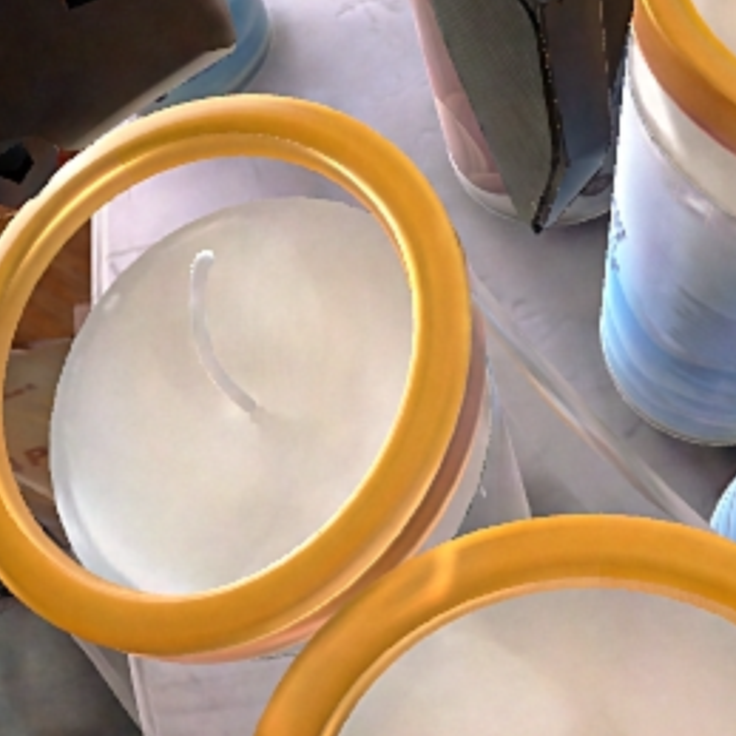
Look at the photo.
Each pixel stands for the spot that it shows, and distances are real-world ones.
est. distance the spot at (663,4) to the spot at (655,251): 5.3 cm.
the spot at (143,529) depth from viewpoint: 11.4 cm.
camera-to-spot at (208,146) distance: 10.4 cm.
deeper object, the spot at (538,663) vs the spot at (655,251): The spot at (655,251).
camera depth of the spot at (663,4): 9.5 cm.
